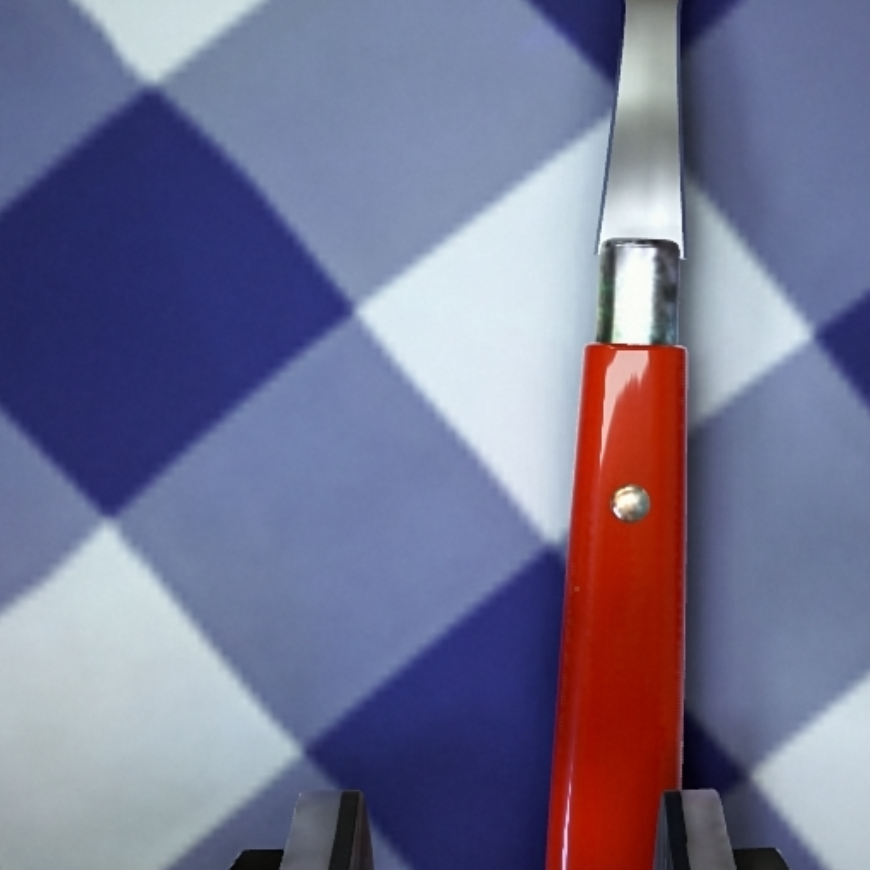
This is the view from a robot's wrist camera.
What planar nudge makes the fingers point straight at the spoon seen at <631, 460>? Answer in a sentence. Translate 15 millimetres to the right and 30 millimetres up.
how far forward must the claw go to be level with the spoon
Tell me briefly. 31 millimetres.
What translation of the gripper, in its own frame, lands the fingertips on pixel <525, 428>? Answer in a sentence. Travel 2 millimetres to the right, 28 millimetres up and 44 millimetres forward.
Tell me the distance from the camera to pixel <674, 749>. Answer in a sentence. That's 149 millimetres.
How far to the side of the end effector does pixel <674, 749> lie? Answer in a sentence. It's 21 millimetres to the right.
